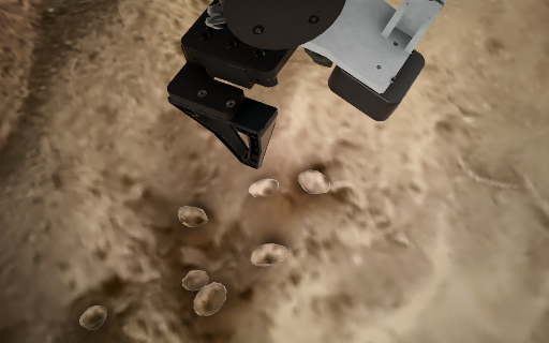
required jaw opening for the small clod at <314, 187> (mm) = 23
